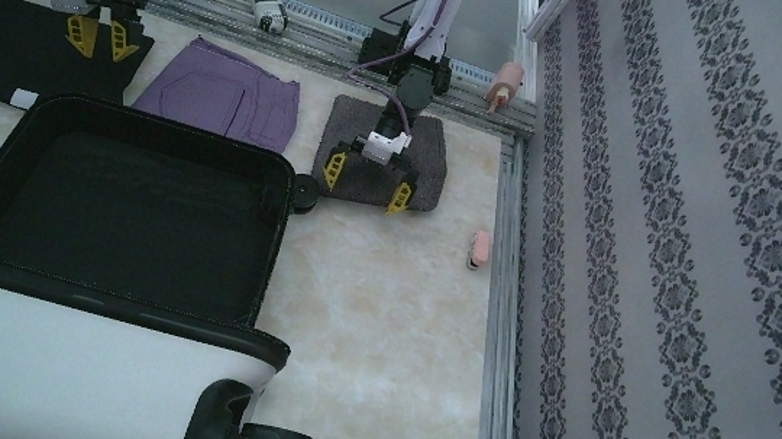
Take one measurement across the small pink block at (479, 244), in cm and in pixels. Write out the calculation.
Physical size ≈ 7.2 cm
Opposite edges: (474, 270), (482, 230)
Apparent size = √((482 − 474)² + (270 − 230)²) = 41 px
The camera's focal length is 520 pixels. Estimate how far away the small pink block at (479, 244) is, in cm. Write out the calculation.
Distance = focal length × physical size / apparent size = 520 × 7.2 / 41 = 91.3 cm
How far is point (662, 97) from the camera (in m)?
0.751
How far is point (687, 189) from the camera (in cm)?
64.5
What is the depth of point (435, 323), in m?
0.853
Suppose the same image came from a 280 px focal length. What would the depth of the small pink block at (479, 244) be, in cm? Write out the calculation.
Distance = focal length × physical size / apparent size = 280 × 7.2 / 41 = 49.2 cm
